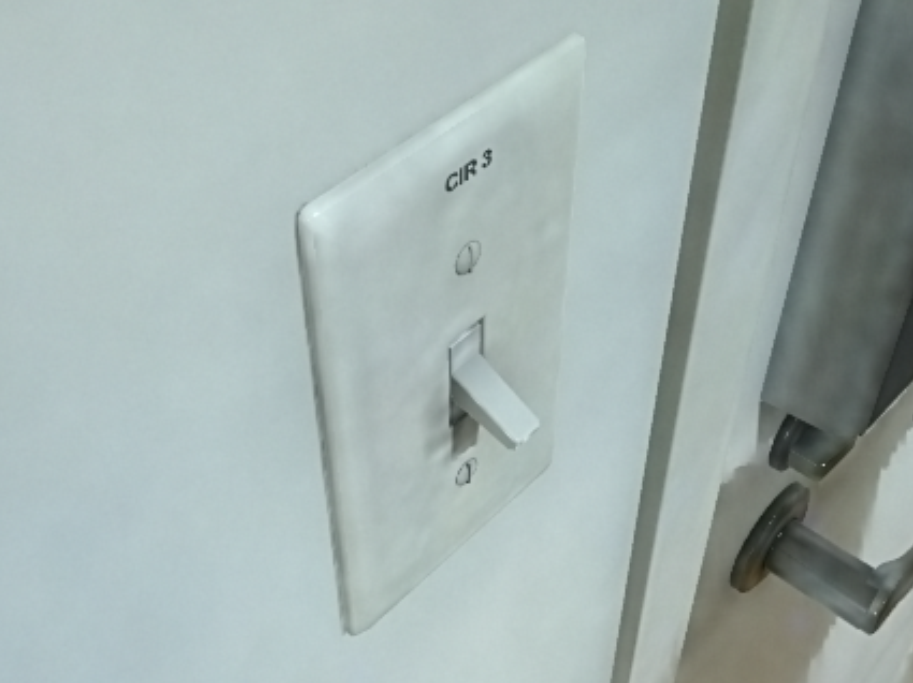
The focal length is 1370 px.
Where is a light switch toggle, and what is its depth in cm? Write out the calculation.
Location: (486, 407)
Opposite edges: (457, 368), (528, 439)
Size in pixels = sqrt((528 - 457)^2 + (439 - 368)^2) = 100 px
Actual size ≈ 1.9 cm
Depth = focal length * actual size / size in pixels = 1370 * 1.9 / 100 = 26.0 cm
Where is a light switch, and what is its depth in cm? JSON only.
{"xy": [477, 224], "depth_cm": 24.0}
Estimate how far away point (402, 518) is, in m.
0.277
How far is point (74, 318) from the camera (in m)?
0.181
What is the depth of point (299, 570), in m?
0.265
